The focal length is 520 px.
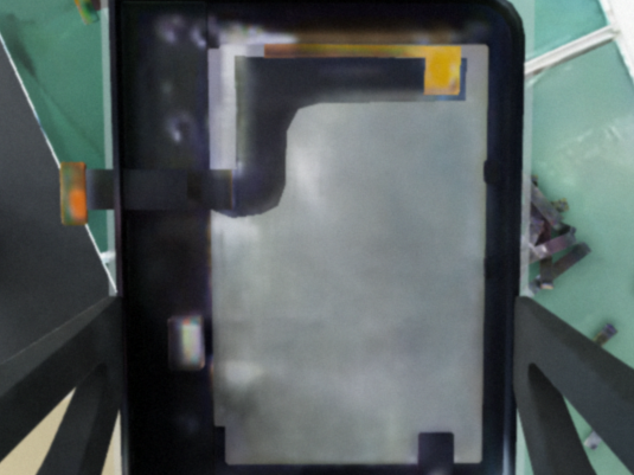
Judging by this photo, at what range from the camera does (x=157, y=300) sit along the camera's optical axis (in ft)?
0.398

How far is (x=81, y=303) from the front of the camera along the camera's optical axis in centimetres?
84.2

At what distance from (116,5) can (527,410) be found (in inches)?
4.87

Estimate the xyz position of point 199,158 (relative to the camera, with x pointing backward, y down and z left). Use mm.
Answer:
(-118, -18, 26)

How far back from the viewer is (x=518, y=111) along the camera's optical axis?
11.3 centimetres

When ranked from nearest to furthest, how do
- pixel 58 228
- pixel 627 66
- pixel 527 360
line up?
pixel 527 360
pixel 627 66
pixel 58 228

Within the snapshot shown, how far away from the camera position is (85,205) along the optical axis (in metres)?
0.118

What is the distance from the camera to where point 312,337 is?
12.2cm

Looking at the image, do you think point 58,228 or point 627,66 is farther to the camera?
point 58,228

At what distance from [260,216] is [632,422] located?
0.080 metres

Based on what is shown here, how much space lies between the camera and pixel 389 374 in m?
0.122

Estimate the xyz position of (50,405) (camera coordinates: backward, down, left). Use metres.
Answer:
(-0.091, 0.029, 0.045)

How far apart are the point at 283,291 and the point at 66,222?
0.050 meters

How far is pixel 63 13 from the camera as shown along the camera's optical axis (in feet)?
0.963

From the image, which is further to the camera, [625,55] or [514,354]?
[625,55]

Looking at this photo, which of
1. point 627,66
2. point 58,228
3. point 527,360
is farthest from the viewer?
point 58,228

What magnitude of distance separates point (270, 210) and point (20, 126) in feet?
2.803

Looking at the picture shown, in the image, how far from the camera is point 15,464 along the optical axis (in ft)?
2.363

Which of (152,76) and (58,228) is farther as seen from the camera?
(58,228)

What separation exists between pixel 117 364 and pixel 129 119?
5.4 cm

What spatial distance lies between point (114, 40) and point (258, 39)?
31 mm

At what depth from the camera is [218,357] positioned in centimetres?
12.3

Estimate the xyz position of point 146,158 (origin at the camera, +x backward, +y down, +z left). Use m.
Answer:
(-0.119, -0.018, 0.038)
